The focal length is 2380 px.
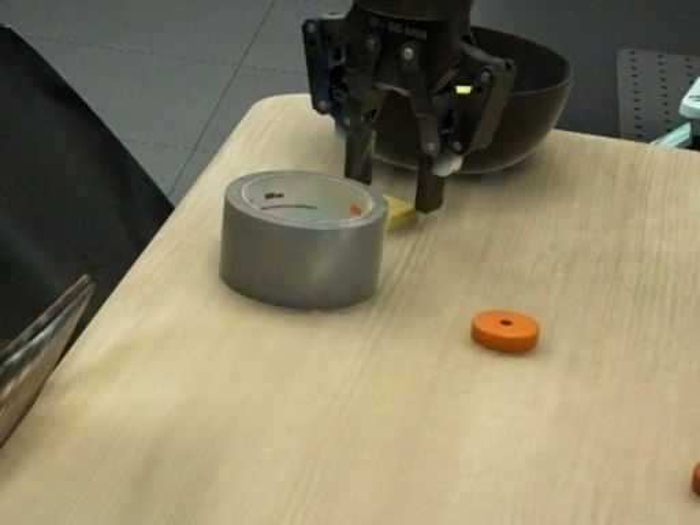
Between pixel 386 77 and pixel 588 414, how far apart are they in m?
0.292

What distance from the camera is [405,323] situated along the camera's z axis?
1307 mm

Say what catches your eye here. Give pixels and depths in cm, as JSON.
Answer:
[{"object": "orange disc", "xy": [506, 337], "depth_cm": 127.7}, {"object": "grey tape roll", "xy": [264, 229], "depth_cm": 129.5}]

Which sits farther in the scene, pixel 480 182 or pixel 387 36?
pixel 480 182

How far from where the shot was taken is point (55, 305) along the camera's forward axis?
1094 millimetres

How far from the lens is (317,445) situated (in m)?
1.151

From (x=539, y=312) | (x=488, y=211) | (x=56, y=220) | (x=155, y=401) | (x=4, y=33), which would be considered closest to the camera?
(x=155, y=401)

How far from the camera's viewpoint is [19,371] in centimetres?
103.4

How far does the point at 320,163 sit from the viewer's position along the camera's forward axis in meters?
1.546

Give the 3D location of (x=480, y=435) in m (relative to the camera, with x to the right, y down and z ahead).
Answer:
(0.065, 0.086, 1.181)

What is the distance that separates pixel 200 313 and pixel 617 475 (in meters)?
0.261

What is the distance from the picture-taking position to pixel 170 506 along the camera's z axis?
1.075 metres

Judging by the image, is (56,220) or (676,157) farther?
(56,220)

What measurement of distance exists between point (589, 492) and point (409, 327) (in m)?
0.202

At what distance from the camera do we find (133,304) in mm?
1291

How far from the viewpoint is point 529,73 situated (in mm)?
1627

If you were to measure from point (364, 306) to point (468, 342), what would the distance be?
67mm

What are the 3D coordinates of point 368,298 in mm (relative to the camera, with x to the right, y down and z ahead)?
(10, 20, 1330)
